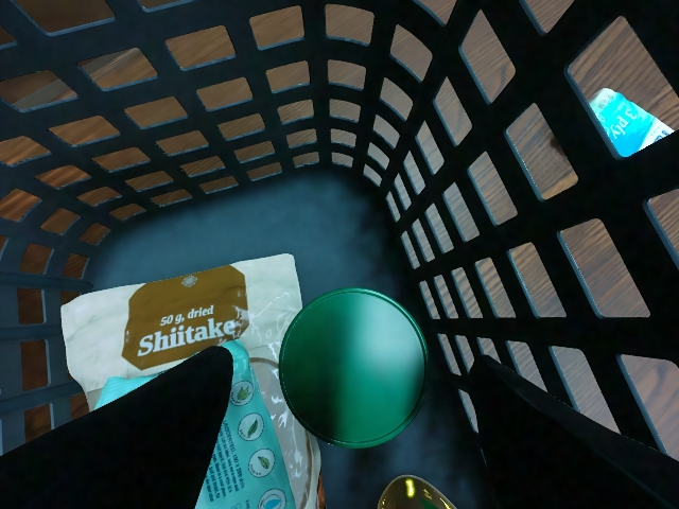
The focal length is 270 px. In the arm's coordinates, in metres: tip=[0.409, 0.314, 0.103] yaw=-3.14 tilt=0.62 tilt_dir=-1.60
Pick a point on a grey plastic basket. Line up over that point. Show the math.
Grey plastic basket: at (317, 205)
Spot straight below the gripper: (346, 353)
Error right in the image ≈ -0.022 m
Error up in the image ≈ 0.103 m
Image right, in the arm's axes = (cos(yaw), sin(yaw)) = (cos(-3.14), sin(-3.14)) = (-1.000, -0.002)
Image up, in the arm's axes = (-sin(yaw), cos(yaw)) = (0.002, -1.000)
Move = error right × image right + error up × image up = -0.022 × (-1.000, -0.002) + 0.103 × (0.002, -1.000) = (0.022, -0.103) m
Goal = tip + move = (0.409, 0.314) + (0.022, -0.103) = (0.431, 0.211) m
Length of the move = √(0.022² + (-0.103)²) = 0.105 m
Lined up already (within 0.02 m)? 0.105 ≥ 0.02, so no
